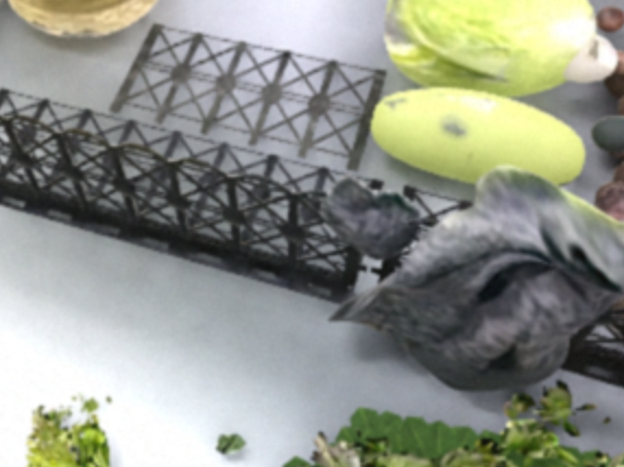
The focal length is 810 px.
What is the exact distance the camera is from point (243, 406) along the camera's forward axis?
583 millimetres

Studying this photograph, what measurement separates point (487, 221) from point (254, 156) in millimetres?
252

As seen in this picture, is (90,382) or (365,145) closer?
(90,382)

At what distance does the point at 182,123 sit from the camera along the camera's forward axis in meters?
0.700

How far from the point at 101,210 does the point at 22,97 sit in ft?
0.523

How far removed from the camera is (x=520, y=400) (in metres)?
0.554

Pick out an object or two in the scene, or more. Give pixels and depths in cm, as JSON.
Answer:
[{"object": "black plastic lattice divider", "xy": [293, 269], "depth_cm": 62.9}, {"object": "dark grey cloth", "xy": [566, 256], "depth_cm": 45.8}]

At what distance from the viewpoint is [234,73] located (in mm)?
730

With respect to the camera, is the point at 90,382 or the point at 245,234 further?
the point at 245,234

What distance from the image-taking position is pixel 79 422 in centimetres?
57.1

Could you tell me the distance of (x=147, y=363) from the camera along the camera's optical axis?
0.594m

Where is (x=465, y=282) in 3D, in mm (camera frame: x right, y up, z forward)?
(88, -27, 509)

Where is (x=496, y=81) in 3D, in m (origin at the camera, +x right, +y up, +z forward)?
(0.142, 0.120, 0.662)

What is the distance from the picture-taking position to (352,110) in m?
0.713

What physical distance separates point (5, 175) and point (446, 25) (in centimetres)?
38.1

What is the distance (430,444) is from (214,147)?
0.933ft

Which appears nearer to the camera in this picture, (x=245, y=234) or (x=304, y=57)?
(x=245, y=234)

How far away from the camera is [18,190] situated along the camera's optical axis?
653 mm
